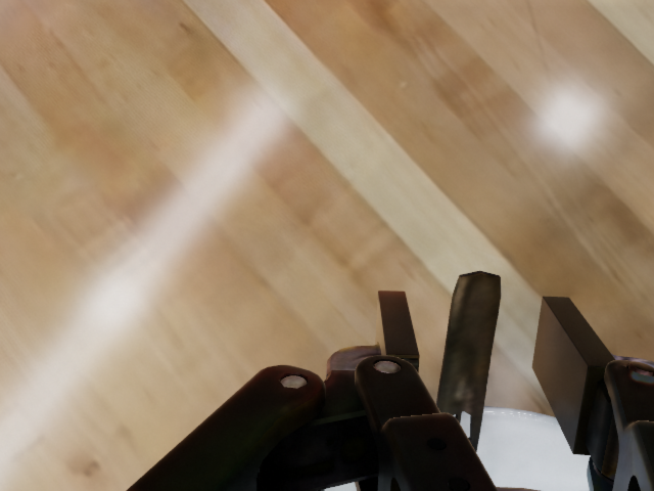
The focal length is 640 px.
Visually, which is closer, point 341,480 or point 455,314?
point 341,480

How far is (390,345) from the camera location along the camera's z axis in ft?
0.447

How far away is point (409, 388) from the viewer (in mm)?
116

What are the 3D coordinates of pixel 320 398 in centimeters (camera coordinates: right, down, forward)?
(-0.1, 2.8, 11.6)

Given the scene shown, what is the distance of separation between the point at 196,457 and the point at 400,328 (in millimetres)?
60

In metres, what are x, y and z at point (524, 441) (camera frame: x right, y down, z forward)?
(0.058, 0.057, 0.188)

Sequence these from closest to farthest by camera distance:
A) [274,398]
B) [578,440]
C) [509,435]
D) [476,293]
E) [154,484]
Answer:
[154,484]
[274,398]
[578,440]
[476,293]
[509,435]

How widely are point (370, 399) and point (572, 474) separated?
0.367ft

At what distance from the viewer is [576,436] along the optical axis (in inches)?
5.33

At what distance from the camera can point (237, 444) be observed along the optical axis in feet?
0.329

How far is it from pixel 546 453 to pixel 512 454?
11mm

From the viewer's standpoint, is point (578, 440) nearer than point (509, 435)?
Yes

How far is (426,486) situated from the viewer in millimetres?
87

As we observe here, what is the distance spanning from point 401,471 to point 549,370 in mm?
76

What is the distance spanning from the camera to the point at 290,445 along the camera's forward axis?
0.116 metres

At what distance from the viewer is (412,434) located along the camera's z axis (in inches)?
3.83

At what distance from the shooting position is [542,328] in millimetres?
163
